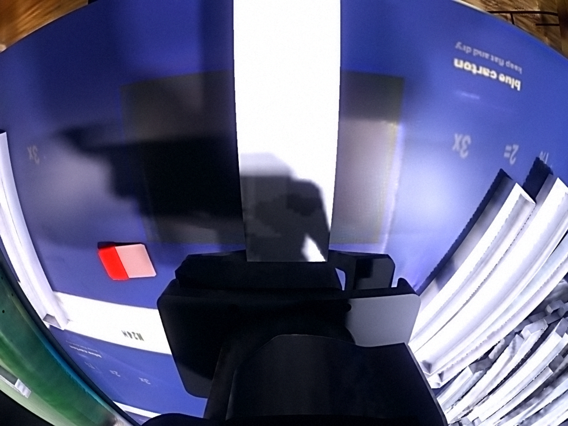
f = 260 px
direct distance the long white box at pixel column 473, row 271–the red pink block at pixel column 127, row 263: 376 millimeters.
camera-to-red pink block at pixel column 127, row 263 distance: 231 millimeters.
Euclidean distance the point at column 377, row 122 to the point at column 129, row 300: 313 millimeters.
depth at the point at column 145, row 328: 287 millimeters.
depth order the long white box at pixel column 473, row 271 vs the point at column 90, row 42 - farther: The long white box at pixel column 473, row 271.
